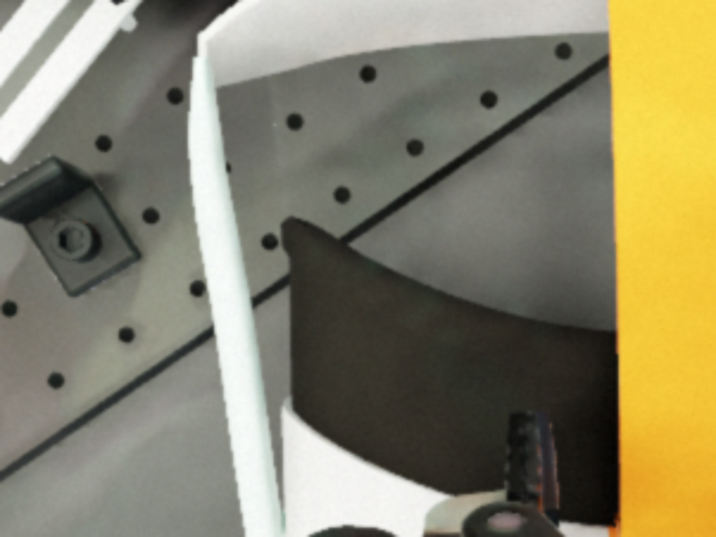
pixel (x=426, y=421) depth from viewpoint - 19 cm
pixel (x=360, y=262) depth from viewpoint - 20 cm
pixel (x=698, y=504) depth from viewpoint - 16 cm
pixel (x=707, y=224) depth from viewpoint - 17 cm
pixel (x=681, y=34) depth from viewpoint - 17 cm
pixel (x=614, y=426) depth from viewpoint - 18 cm
